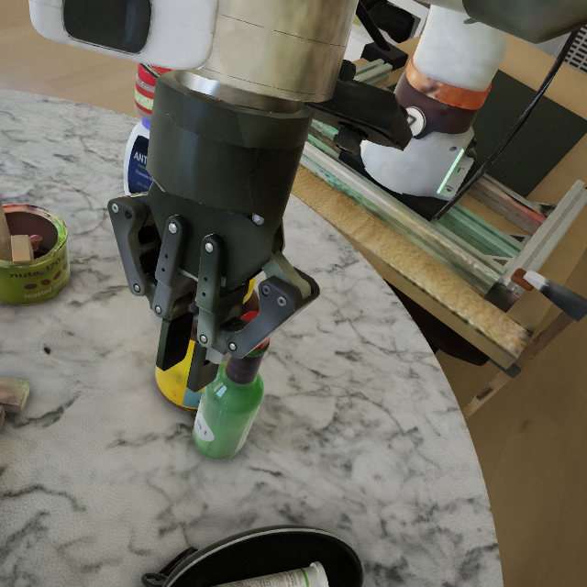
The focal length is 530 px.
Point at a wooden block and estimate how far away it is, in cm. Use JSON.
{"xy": [18, 253], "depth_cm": 48.5}
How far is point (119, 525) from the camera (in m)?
0.426
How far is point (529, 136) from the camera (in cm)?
113.7
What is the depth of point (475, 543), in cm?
49.4
